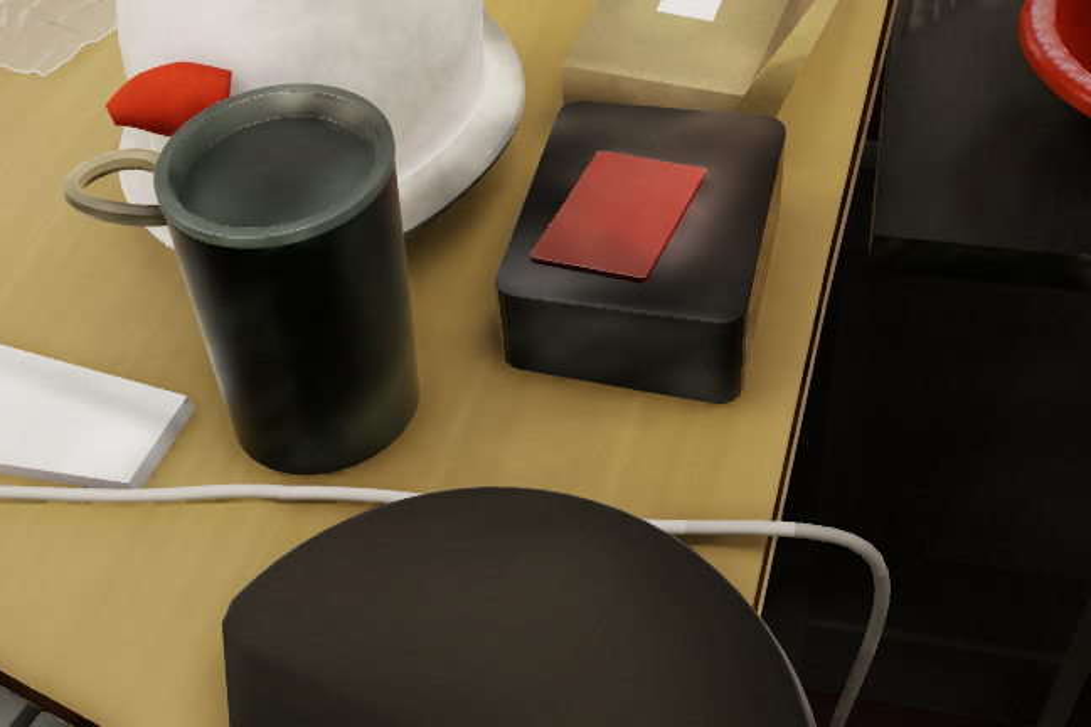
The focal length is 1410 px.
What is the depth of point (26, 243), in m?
0.65
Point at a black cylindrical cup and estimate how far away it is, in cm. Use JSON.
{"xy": [261, 290], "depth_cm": 46.1}
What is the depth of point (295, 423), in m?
0.51
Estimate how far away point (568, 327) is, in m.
0.53
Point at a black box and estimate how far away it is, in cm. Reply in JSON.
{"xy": [714, 381], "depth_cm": 52.8}
